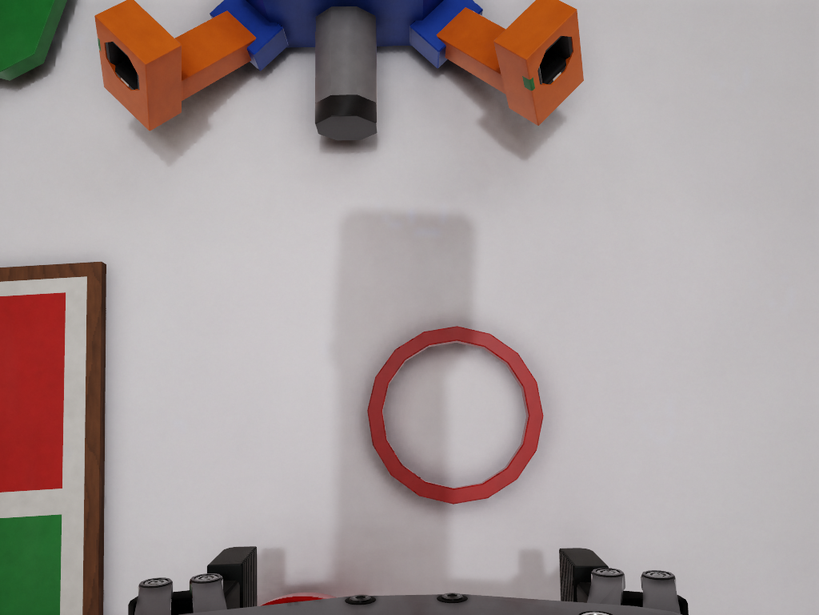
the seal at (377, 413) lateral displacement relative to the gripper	0.010 m left
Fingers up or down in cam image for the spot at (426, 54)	up
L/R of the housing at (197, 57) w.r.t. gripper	left
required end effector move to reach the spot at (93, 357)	0.104 m left; 0.055 m up; 0.060 m forward
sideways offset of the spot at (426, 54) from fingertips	0.006 m right
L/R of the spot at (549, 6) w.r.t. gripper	right
